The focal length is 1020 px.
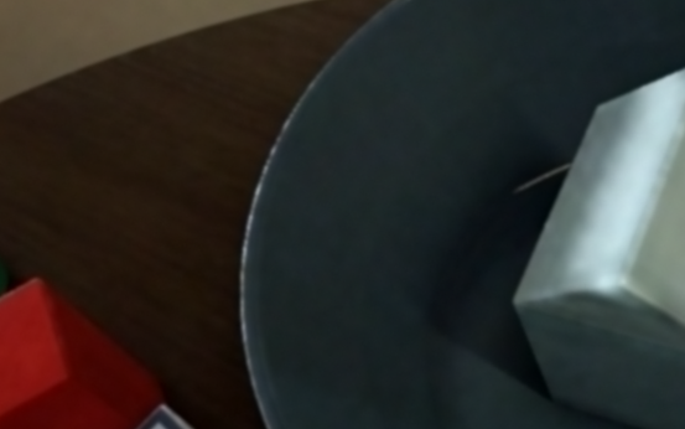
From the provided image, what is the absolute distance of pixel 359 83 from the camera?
247mm

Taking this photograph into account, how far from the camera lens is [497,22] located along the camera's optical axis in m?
0.256

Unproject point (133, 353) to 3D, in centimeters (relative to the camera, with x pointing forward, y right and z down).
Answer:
(29.9, -5.8, 3.9)

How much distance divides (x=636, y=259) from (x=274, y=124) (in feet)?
0.568

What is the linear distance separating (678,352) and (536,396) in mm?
65

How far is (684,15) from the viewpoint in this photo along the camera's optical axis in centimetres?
25.0

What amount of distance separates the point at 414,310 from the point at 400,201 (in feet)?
0.092

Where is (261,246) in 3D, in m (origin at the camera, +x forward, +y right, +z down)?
(0.223, -0.017, 0.007)

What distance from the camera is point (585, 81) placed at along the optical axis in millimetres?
268

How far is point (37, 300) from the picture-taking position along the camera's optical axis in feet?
0.792

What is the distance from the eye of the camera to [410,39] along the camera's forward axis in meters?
0.251

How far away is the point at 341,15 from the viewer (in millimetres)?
347

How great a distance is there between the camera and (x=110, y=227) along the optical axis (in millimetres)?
328
